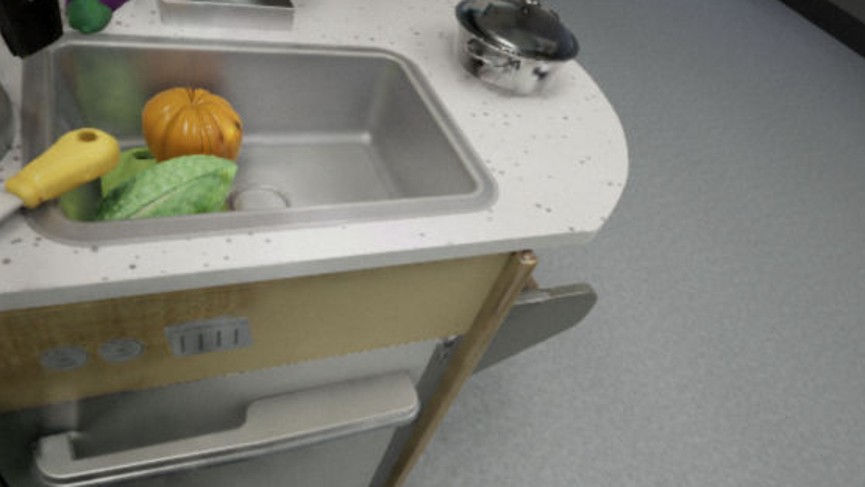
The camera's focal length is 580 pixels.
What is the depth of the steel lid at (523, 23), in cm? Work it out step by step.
Real span ≈ 8.7 cm
Opposite edges: (465, 4), (574, 40)
Span in pixels = √((574 - 465)² + (40 - 4)²) = 115 px
Depth = focal length · real span / span in pixels = 580 · 8.7 / 115 = 43.9 cm
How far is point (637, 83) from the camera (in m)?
1.840
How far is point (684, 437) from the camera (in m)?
0.970
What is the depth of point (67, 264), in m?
0.253
